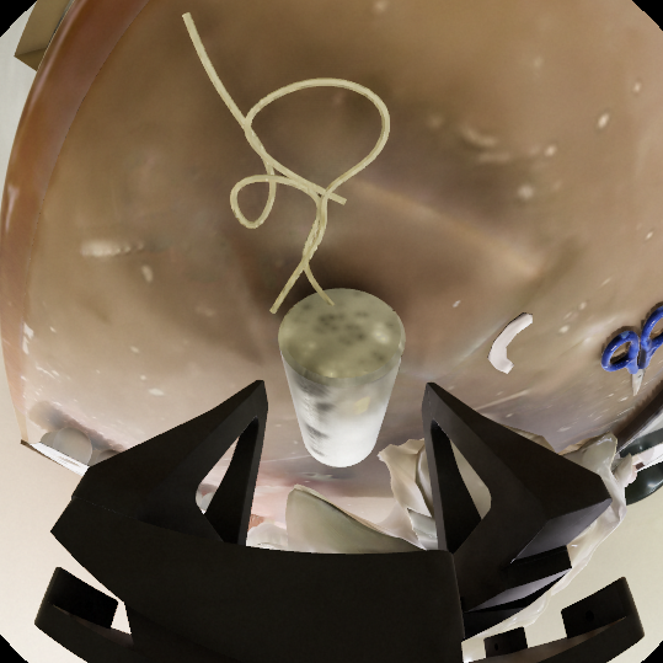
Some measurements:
Question: Check which of the white cylinder at (321,364) and the surface at (225,306) is farther from the camera.
Answer: the surface at (225,306)

Question: Along the viewing direction, how far away is the surface at (103,228)? Report lengths in cm. Roughly is fine.
Answer: about 7 centimetres

Question: Which is further into the scene, the surface at (455,662) or the curved white scrap at (500,352)?
Answer: the curved white scrap at (500,352)

